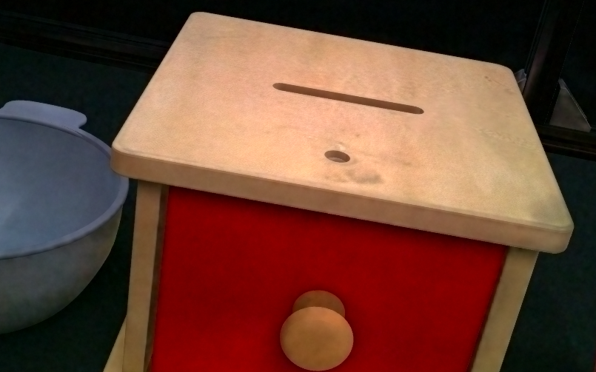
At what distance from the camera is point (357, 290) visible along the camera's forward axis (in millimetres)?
299

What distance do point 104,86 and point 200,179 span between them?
0.323 metres

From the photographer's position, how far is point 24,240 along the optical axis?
40.4 centimetres

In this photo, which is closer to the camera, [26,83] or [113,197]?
[113,197]

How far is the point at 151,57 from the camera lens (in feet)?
1.969

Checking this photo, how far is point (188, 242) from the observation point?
0.295 m

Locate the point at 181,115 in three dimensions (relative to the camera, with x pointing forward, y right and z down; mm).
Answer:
(300, -40, -24)

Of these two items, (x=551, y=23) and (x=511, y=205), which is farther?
(x=551, y=23)

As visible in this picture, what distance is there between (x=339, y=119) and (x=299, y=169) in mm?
47

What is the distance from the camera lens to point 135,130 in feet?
0.935

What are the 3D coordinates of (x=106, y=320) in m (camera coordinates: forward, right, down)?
(0.368, -0.081, 0.057)

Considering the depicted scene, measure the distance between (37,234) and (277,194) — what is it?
0.594 ft

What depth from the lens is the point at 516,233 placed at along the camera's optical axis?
274mm

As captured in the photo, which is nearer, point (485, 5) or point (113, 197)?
point (113, 197)

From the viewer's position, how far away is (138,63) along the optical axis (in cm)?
60.4

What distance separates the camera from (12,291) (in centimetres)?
32.1

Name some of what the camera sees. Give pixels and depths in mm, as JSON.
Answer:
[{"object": "wooden box", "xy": [447, 204], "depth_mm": 275}]
